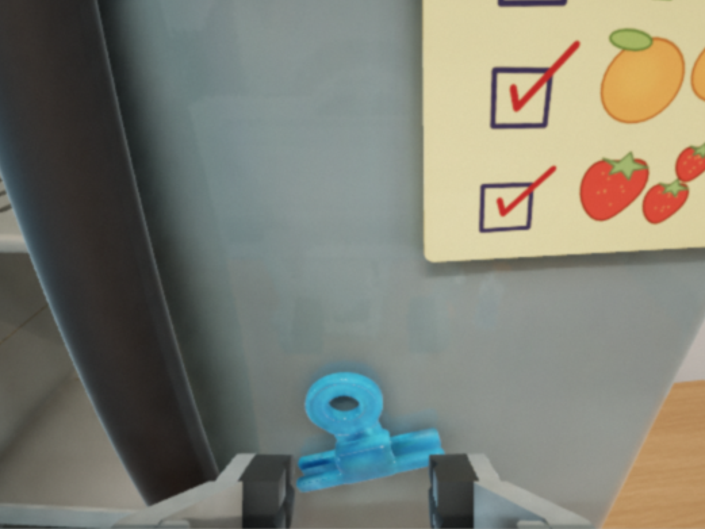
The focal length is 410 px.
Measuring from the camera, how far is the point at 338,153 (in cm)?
9.3

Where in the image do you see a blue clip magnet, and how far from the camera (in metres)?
(376, 459), 0.131 metres

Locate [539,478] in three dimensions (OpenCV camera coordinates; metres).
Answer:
(0.071, 0.081, 0.151)

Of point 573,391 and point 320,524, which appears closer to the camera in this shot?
point 573,391

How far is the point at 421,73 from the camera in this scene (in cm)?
8.3

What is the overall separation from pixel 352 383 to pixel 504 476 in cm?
7.7

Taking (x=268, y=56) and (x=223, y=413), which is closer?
(x=268, y=56)

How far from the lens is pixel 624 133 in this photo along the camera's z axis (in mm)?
84

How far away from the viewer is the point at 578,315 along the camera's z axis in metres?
0.114

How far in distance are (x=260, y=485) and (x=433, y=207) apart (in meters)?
0.074

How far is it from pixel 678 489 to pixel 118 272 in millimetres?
625

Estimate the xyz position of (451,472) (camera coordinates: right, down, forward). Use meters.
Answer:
(0.023, 0.049, 0.095)

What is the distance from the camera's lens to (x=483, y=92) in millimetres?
80

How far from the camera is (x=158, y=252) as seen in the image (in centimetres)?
10.9

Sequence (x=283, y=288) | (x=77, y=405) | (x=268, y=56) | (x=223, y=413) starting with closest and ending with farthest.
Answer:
(x=268, y=56)
(x=283, y=288)
(x=223, y=413)
(x=77, y=405)

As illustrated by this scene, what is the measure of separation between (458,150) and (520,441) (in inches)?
4.27

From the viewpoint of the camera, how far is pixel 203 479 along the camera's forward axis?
12.1cm

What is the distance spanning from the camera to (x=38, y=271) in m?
0.083
